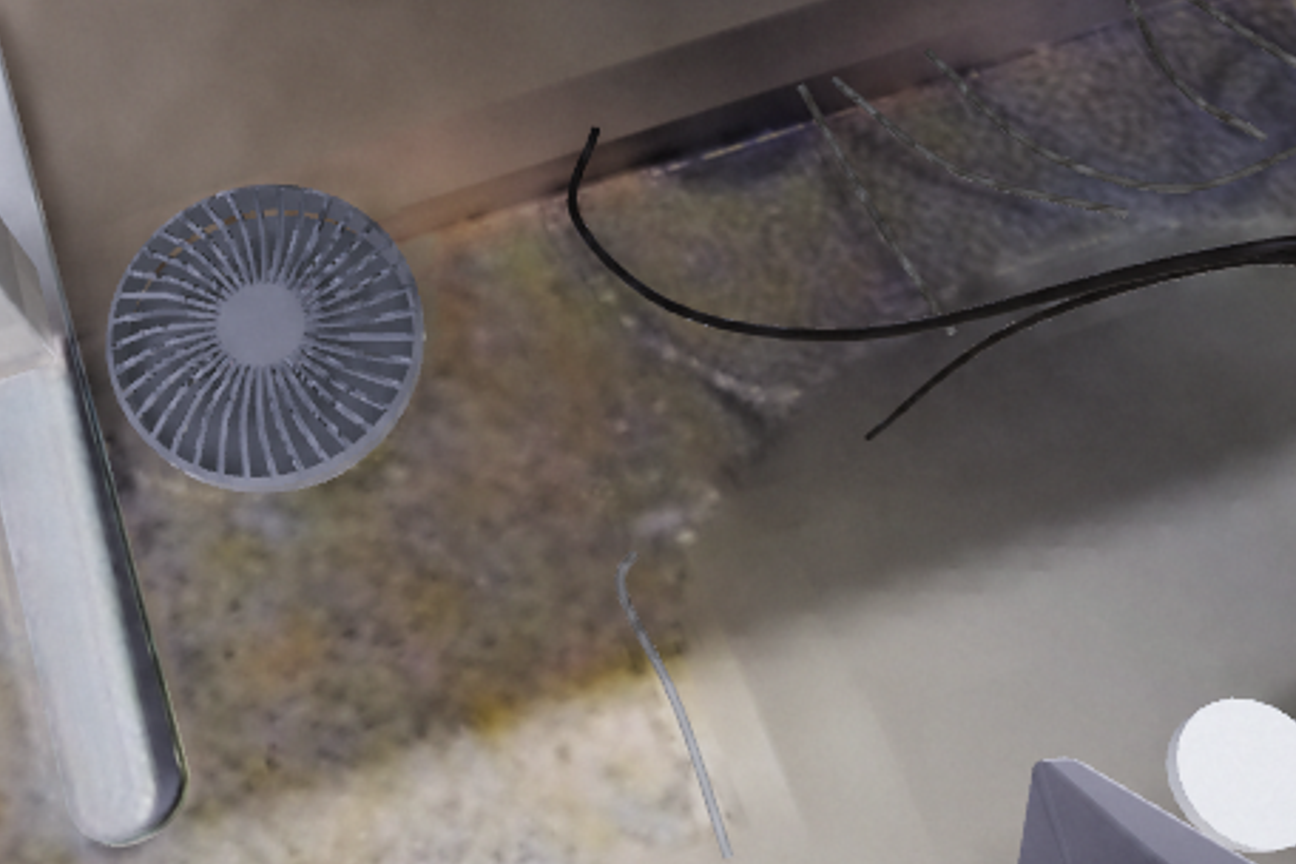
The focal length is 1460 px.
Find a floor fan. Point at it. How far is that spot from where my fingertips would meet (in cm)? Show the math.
Where the fingertips would meet: at (474, 859), depth ≈ 11.1 cm
Floor fan: at (305, 328), depth ≈ 94.5 cm
Forward = object depth − fingertip depth = 94.5 − 11.1 = 83.4 cm
Right of the fingertips ≈ -11.4 cm
Down from the fingertips ≈ -1.3 cm
Distance = √(forward² + right² + down²) = √(83.4² + (-11.4)² + (-1.3)²) = 84.2 cm
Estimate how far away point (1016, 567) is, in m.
0.93
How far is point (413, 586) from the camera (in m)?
0.95
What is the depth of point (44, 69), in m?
1.16
